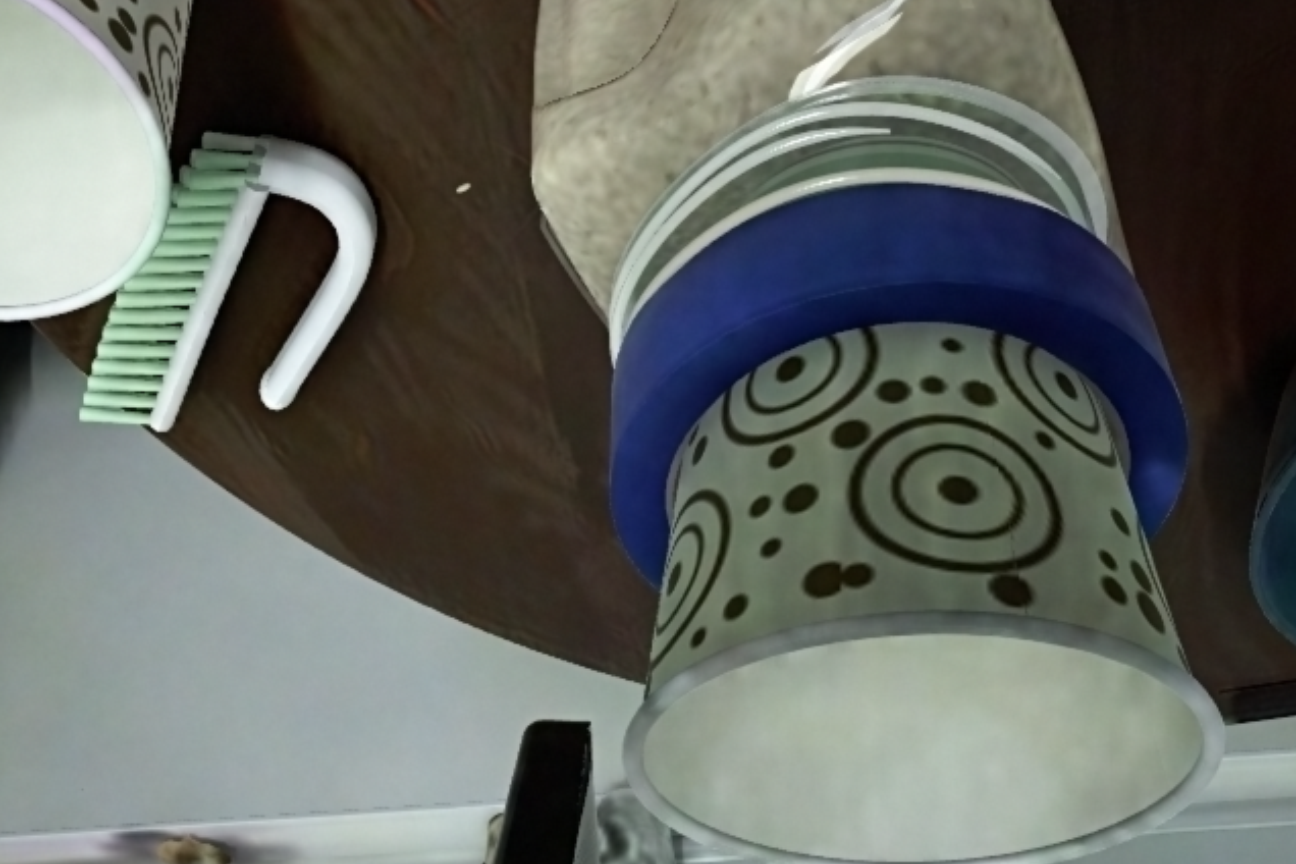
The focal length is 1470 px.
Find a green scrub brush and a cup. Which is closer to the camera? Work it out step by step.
Green scrub brush: at (127, 337), depth ≈ 42.8 cm
Cup: at (983, 532), depth ≈ 19.6 cm
Depths: 19.6 < 42.8
Closer to the camera: cup
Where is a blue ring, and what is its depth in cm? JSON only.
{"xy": [754, 284], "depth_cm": 22.8}
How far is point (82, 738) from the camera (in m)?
1.17
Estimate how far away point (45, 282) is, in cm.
31.1
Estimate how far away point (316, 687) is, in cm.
117.4
